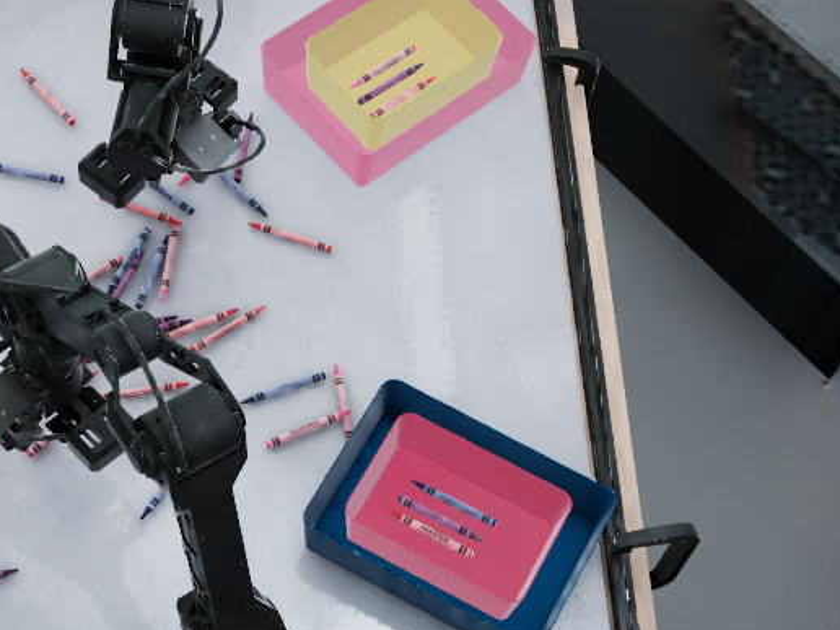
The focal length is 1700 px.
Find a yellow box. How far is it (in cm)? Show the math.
Location: (463, 33)
Edge pixels: (325, 105), (475, 8)
Size in the image = sqrt((475 - 325)**2 + (105 - 8)**2) = 179 px
Real size ~ 19.9 cm
Distance from the camera = focal length * real size / size in the image = 1700 * 19.9 / 179 = 189.0 cm
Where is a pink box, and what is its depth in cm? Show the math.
Location: (523, 531)
Edge pixels: (368, 468), (543, 561)
Size in the image = sqrt((543 - 368)**2 + (561 - 468)**2) = 198 px
Real size ~ 19.4 cm
Distance from the camera = focal length * real size / size in the image = 1700 * 19.4 / 198 = 166.6 cm
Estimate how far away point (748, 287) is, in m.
2.70
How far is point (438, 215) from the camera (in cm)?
183.8
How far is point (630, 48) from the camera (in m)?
2.67
